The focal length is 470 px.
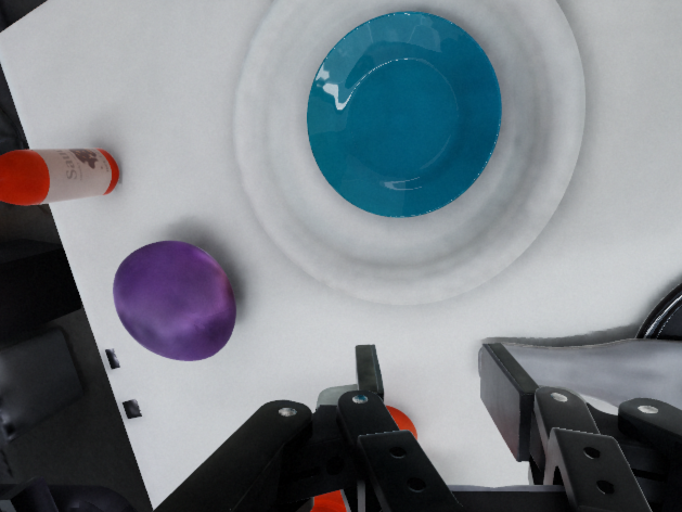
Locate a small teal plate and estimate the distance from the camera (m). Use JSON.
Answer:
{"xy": [408, 104], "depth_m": 0.239}

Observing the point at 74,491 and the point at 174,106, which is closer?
the point at 174,106

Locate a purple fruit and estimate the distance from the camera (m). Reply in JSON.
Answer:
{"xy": [194, 316], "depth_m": 0.261}

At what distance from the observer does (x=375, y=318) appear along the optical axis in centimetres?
27.6

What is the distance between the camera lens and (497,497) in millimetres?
91

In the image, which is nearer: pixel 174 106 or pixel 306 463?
pixel 306 463

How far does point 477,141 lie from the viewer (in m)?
0.225

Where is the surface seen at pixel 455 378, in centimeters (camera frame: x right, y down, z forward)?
(6.5, 6.9, 26.6)

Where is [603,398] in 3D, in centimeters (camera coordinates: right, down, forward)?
(12.5, 6.8, 22.7)

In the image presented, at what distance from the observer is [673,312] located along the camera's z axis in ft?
0.704

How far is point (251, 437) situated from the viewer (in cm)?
10.7

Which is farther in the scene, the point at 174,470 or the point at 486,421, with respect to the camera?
the point at 174,470

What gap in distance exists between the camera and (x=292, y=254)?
0.264 meters

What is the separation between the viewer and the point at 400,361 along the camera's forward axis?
276 mm

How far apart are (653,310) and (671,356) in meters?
0.021

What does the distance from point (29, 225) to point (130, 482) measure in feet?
3.027

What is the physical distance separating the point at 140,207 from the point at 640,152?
0.294 metres

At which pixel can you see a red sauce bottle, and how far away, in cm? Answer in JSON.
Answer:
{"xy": [5, 171], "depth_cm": 25.0}

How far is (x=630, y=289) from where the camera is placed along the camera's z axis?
0.739 feet

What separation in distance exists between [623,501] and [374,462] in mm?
43
